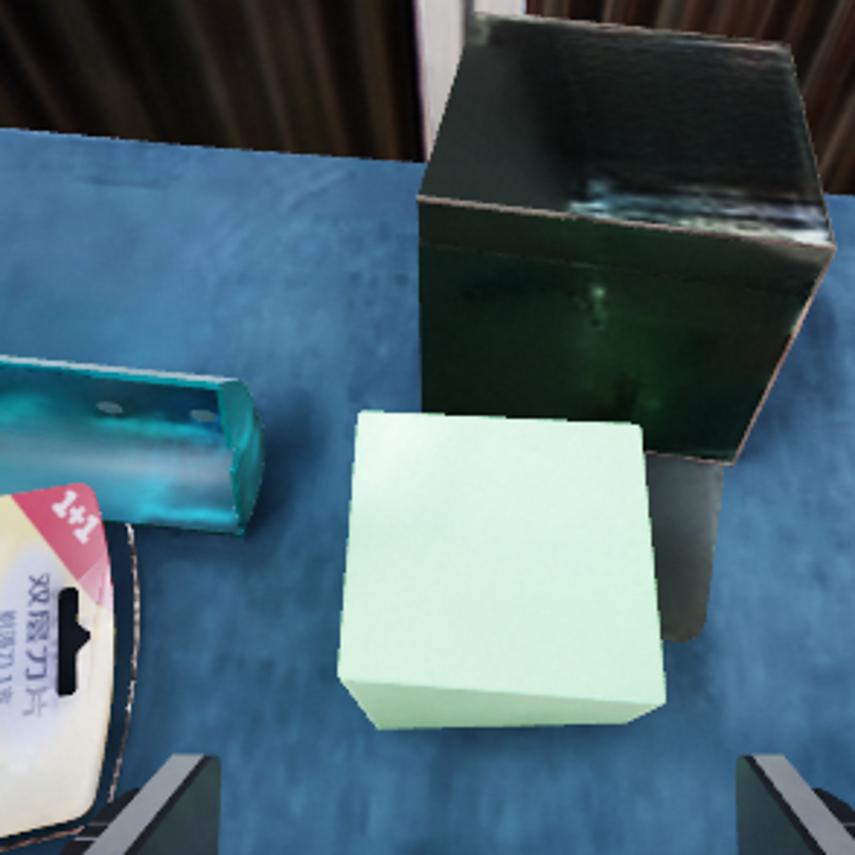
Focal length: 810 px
Query: Are you pointing at the point at 629,737 closely enough that the miss is under 20 millimetres?
Result: No.
Query: Please estimate the fingertips' distance from the green block. Answer in a sentence.
Result: The distance separating the green block from the fingertips is 49 millimetres.
Query: How much further along its pointing direction must the tool tip go to reach the level of the black box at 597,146? Answer in a sentence.
Result: Along where the gripper points, the separation between its tips and the black box is 74 millimetres.
Query: what sideways move puts the gripper in line with the black box? Answer in a sentence.
Result: The arm's lateral step to align the jaws with the black box is 32 millimetres right.
Query: how far is the black box off the gripper line vertically in the hand cam
Answer in a sentence.
Result: From the hand camera's perspective, the black box is offset from the gripper centerline by 138 millimetres up.
Query: what depth is the point at 629,737 at
Answer in a sentence.
Result: The point at 629,737 has a depth from the camera of 224 millimetres.
